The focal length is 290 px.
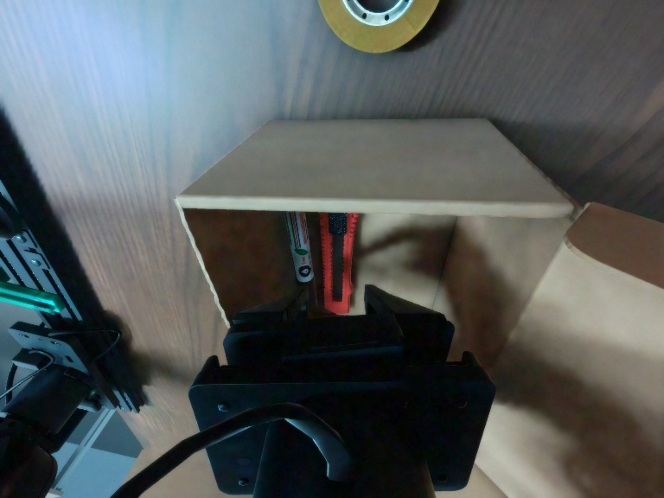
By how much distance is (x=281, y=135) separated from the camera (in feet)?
0.504

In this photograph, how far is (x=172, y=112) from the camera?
0.187m

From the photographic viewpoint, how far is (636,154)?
16.5 centimetres

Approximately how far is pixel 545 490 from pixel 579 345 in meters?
0.105

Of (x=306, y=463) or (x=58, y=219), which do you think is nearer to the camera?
(x=306, y=463)

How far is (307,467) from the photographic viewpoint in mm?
75

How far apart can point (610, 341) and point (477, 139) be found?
9.5 centimetres

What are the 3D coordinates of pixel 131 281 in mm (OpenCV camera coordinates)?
(-216, 35, 308)

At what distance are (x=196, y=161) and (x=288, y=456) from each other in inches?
7.69

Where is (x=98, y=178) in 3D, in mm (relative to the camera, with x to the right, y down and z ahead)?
(-187, -56, 229)

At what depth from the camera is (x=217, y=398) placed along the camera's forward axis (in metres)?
0.095

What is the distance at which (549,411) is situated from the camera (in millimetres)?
128

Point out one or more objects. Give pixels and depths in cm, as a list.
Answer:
- yellow tape roll (389, 39): 13.3 cm
- red box cutter (334, 258): 23.2 cm

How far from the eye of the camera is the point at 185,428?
0.606m

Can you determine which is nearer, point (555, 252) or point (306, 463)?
point (306, 463)

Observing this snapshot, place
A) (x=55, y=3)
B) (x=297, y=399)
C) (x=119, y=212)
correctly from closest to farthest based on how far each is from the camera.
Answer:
(x=297, y=399), (x=55, y=3), (x=119, y=212)

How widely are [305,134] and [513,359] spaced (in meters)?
0.150

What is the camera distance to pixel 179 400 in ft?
1.674
